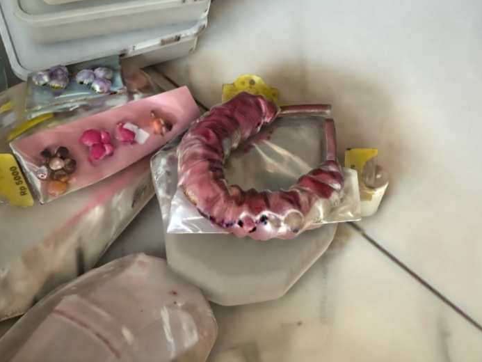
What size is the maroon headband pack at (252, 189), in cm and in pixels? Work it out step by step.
Physical span ≈ 15.0 cm
Edges: (187, 126), (320, 255)
Span in the image = sqrt((320 - 187)^2 + (255 - 126)^2) = 185 px
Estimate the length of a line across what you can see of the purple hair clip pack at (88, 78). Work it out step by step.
Physical span ≈ 8.4 cm
Edges: (25, 91), (123, 72)
Span in the image = sqrt((123 - 25)^2 + (91 - 72)^2) = 100 px
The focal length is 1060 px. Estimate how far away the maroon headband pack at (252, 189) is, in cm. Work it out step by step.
Depth = focal length * physical span / span in the image = 1060 * 15.0 / 185 = 85.9 cm
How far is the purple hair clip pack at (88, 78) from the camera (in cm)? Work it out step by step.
Depth = focal length * physical span / span in the image = 1060 * 8.4 / 100 = 89.0 cm
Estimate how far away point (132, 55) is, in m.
0.94
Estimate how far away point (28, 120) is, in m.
0.87
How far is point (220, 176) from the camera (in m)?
0.82
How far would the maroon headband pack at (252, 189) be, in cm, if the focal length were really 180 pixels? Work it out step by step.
Depth = focal length * physical span / span in the image = 180 * 15.0 / 185 = 14.6 cm
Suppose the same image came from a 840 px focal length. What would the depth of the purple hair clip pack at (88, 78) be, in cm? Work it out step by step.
Depth = focal length * physical span / span in the image = 840 * 8.4 / 100 = 70.6 cm
